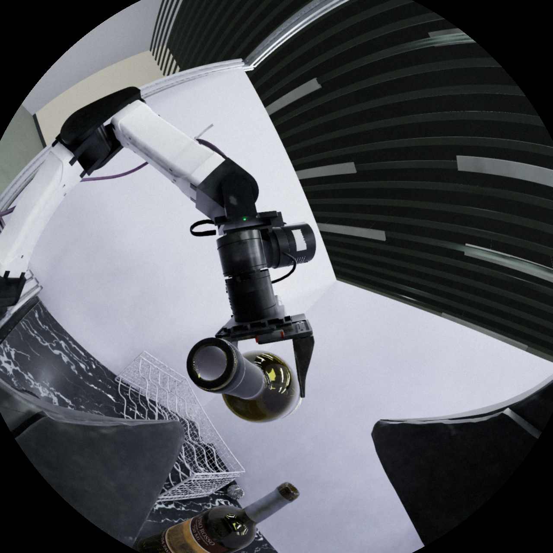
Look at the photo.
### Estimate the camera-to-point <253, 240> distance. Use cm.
approximately 24.2 cm

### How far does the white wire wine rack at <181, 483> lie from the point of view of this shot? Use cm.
approximately 21.9 cm

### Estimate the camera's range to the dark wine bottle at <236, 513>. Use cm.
approximately 13.9 cm

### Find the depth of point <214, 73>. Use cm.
approximately 46.1 cm

